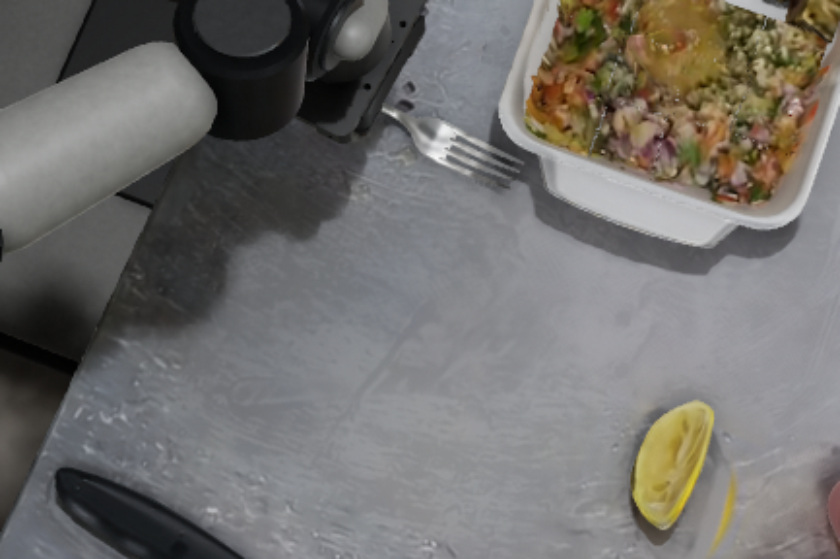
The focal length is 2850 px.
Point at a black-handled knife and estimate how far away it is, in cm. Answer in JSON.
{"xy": [107, 503], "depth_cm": 161.3}
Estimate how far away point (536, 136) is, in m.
1.67
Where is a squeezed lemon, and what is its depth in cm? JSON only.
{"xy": [689, 435], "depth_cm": 164.9}
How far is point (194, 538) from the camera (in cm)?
161.7
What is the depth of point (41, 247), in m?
2.42
